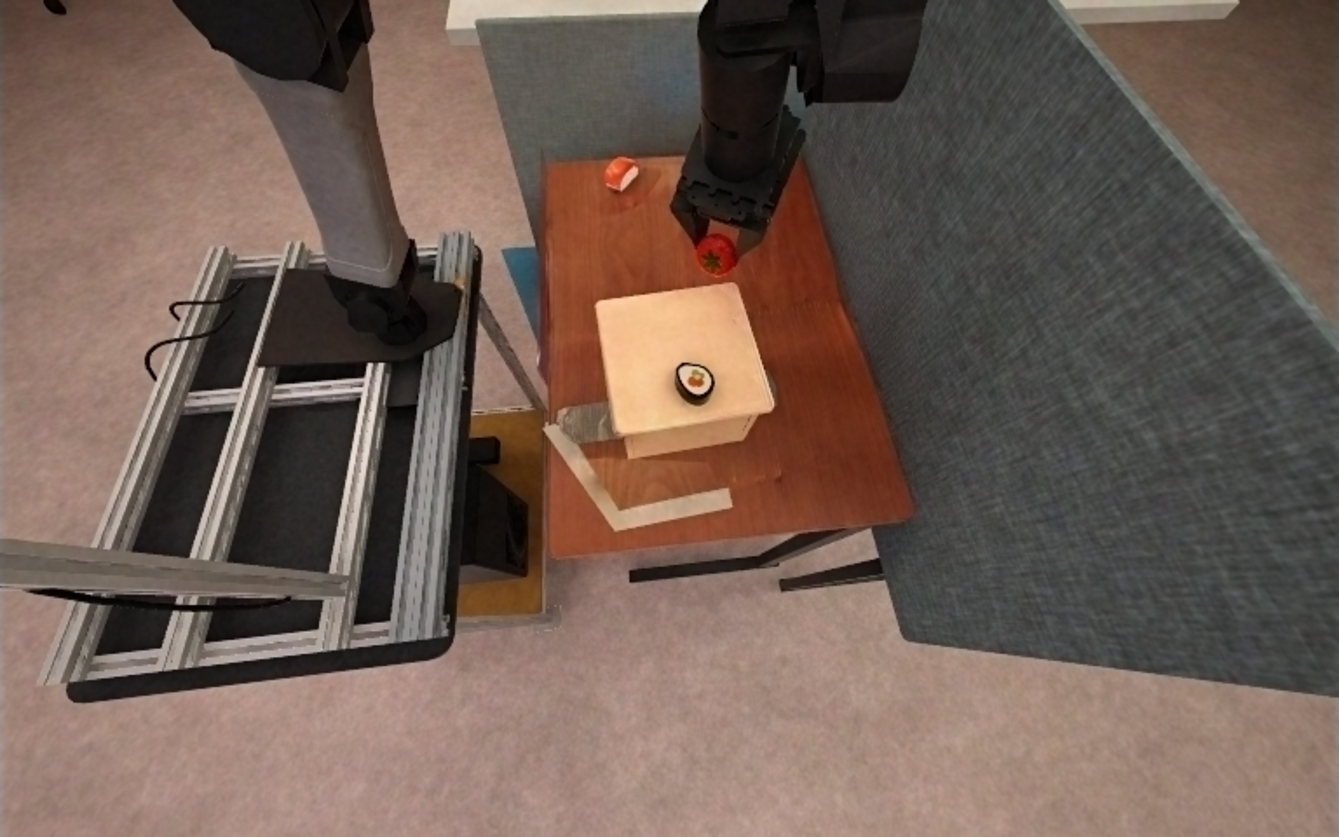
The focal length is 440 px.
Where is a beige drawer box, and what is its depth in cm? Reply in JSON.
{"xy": [652, 349], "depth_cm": 44.1}
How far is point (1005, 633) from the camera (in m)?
0.381
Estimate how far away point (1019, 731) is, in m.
0.992
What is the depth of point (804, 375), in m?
0.555
